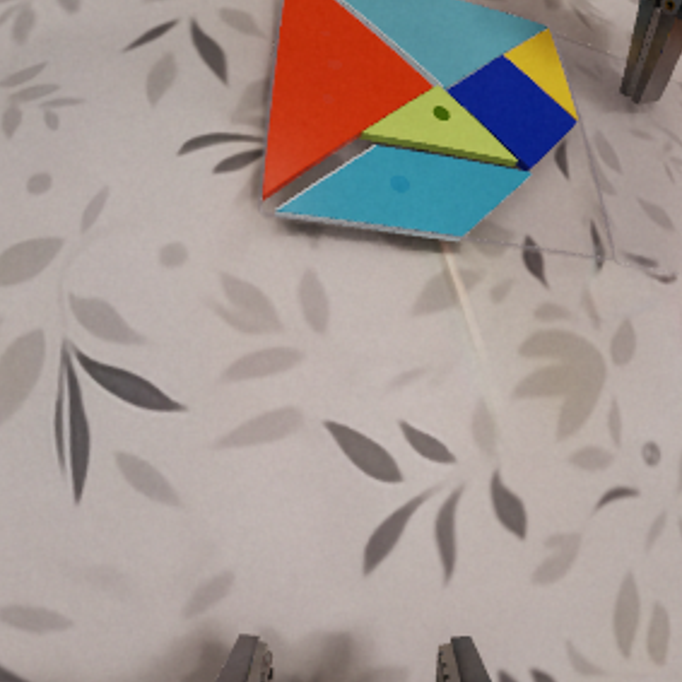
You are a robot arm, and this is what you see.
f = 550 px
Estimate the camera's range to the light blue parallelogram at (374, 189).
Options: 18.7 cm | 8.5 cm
18.7 cm
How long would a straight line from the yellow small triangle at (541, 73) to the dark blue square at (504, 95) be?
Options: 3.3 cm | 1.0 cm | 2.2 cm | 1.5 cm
3.3 cm
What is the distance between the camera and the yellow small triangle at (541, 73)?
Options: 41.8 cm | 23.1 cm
23.1 cm
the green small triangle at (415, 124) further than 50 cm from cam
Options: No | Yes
No
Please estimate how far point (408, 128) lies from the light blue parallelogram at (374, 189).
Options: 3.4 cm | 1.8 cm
3.4 cm
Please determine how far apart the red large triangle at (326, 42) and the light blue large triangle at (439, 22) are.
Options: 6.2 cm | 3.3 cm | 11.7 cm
6.2 cm
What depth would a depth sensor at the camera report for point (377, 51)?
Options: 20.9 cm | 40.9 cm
20.9 cm
